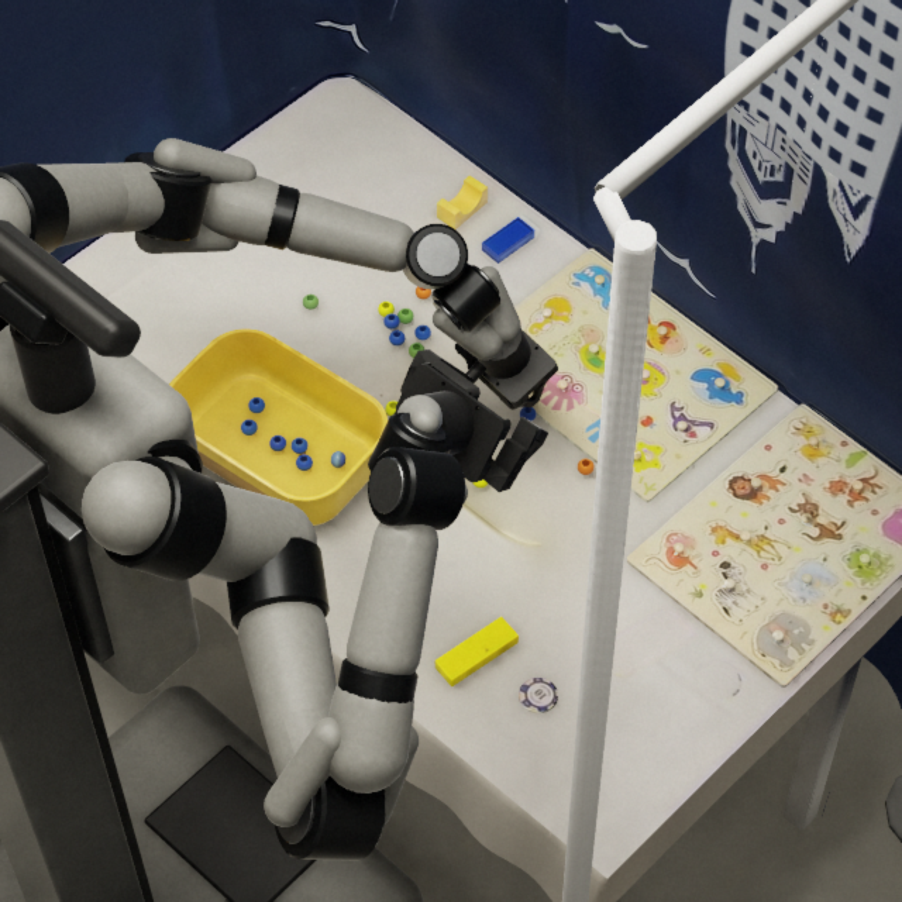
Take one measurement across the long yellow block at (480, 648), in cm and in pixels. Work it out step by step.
Physical size ≈ 9.0 cm
Edges: (441, 675), (511, 628)
Size in the image = √((511 - 441)² + (675 - 628)²) = 84 px
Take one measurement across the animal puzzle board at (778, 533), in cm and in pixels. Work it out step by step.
Physical size ≈ 22.6 cm
Edges: (720, 473), (858, 617)
Size in the image = √((858 - 720)² + (617 - 473)²) = 199 px
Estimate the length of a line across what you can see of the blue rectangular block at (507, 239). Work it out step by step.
Physical size ≈ 6.3 cm
Edges: (487, 255), (528, 225)
Size in the image = √((528 - 487)² + (255 - 225)²) = 51 px
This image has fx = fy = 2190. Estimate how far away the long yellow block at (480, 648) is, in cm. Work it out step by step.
Depth = focal length · physical size / size in the image = 2190 · 9.0 / 84 = 234.6 cm
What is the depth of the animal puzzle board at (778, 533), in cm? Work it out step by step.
Depth = focal length · physical size / size in the image = 2190 · 22.6 / 199 = 248.7 cm
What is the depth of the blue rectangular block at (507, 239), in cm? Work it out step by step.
Depth = focal length · physical size / size in the image = 2190 · 6.3 / 51 = 270.5 cm
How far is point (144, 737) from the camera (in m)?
2.864
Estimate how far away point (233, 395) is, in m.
2.507
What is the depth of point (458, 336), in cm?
227.8
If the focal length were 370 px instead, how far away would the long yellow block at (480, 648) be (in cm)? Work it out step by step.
Depth = focal length · physical size / size in the image = 370 · 9.0 / 84 = 39.6 cm
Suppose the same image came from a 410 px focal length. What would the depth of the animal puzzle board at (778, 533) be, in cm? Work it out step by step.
Depth = focal length · physical size / size in the image = 410 · 22.6 / 199 = 46.6 cm
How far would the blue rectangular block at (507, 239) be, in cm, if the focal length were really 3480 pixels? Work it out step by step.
Depth = focal length · physical size / size in the image = 3480 · 6.3 / 51 = 429.9 cm
